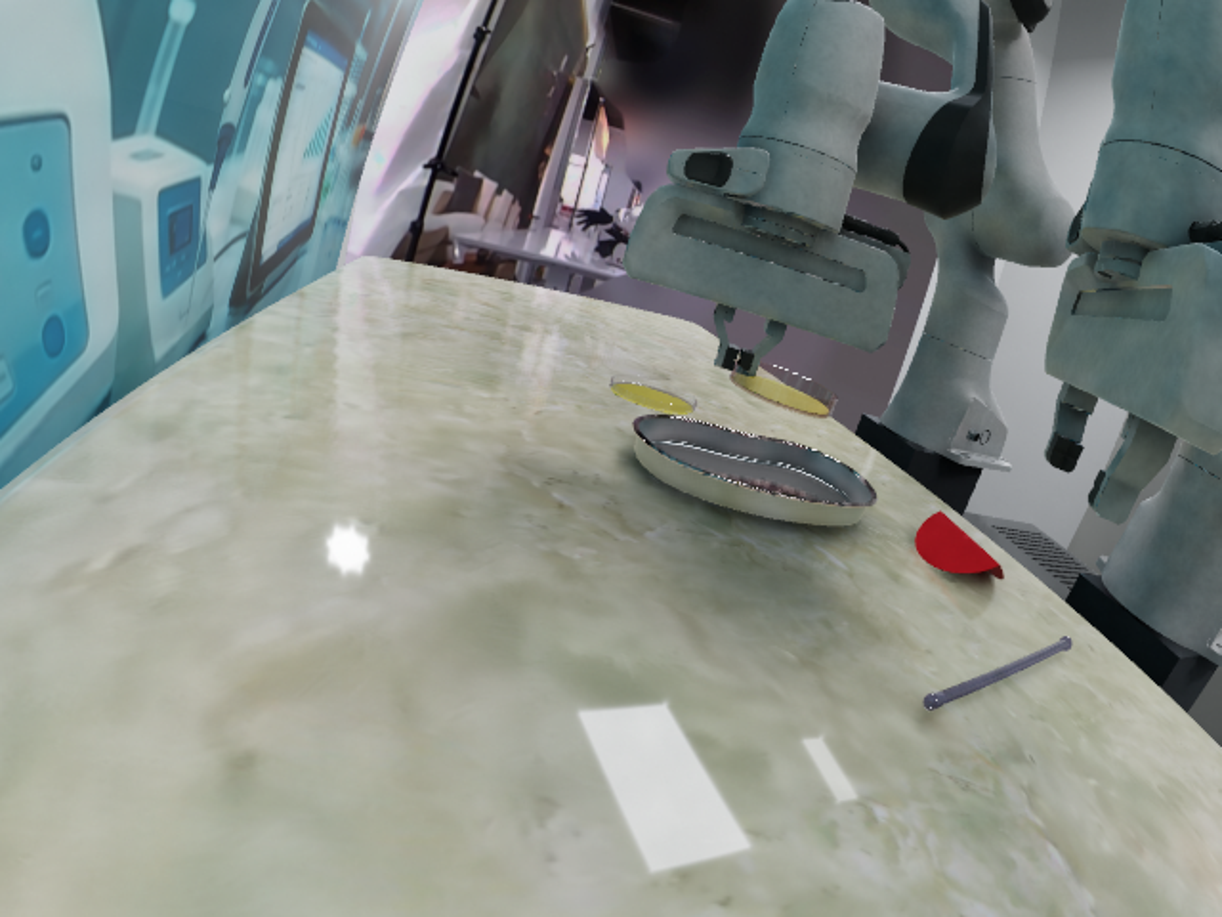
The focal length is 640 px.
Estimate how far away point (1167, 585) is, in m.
0.392
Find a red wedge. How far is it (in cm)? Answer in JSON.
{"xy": [936, 545], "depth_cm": 42.0}
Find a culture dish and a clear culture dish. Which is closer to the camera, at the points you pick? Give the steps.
Culture dish: pixel (667, 396), depth ≈ 63.8 cm
Clear culture dish: pixel (785, 398), depth ≈ 42.8 cm
Comparison: 42.8 < 63.8
Closer to the camera: clear culture dish
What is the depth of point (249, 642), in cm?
18.9
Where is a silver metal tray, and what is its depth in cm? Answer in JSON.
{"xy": [799, 484], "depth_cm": 48.9}
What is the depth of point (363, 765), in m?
0.161
